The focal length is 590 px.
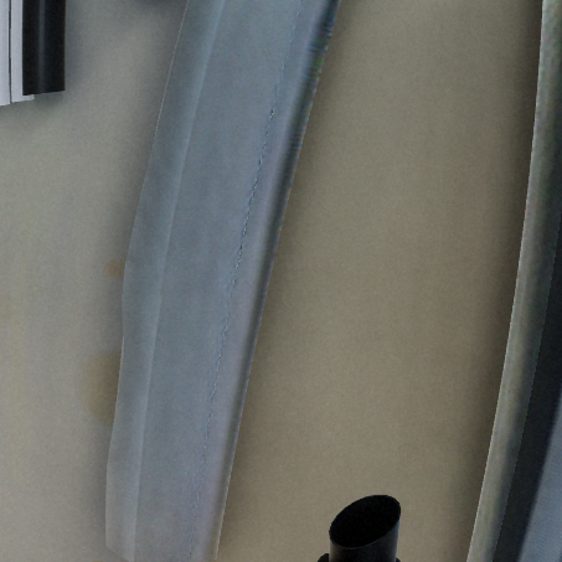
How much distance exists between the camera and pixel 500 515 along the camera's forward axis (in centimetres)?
14.6

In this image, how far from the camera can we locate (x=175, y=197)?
133 mm

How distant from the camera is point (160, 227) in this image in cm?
13.7

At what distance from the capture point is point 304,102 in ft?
0.42

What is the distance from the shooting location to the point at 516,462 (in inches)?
5.44

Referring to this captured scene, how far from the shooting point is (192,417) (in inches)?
5.97

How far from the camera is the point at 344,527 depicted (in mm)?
92

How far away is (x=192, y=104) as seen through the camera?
126 millimetres

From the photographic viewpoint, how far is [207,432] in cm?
15.3
